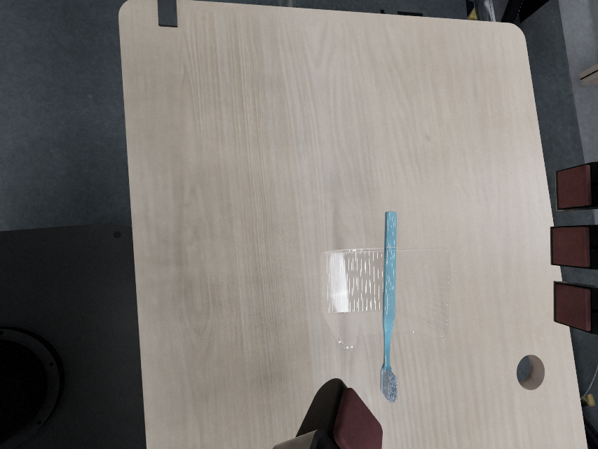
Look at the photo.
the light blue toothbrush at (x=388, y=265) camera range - 24.6 centimeters
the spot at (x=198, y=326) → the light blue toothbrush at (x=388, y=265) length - 23.1 centimeters
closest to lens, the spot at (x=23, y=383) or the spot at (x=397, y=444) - the spot at (x=397, y=444)
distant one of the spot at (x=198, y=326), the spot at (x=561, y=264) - the spot at (x=198, y=326)
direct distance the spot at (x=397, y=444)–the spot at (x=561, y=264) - 32.1 centimeters
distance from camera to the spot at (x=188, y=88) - 33.8 centimeters
